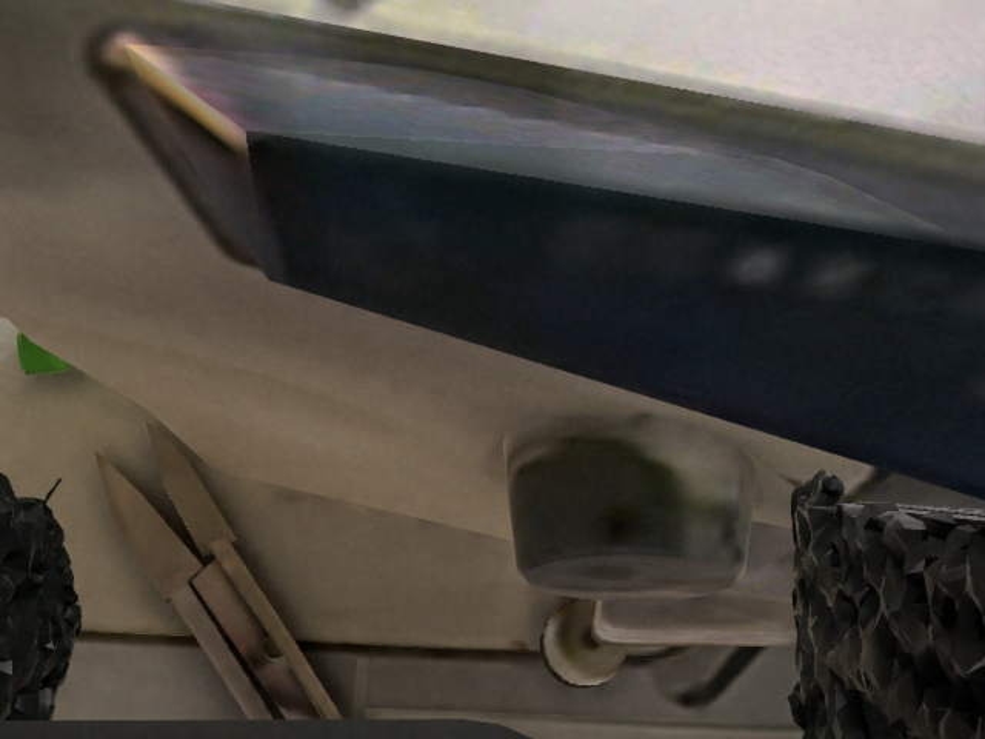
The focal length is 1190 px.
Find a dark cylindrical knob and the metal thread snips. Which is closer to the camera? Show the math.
Dark cylindrical knob: pixel (597, 482), depth ≈ 23.3 cm
Metal thread snips: pixel (294, 679), depth ≈ 31.9 cm
Depths: 23.3 < 31.9
Closer to the camera: dark cylindrical knob
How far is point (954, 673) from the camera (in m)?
0.062
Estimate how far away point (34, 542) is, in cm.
9.9
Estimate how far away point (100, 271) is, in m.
0.195
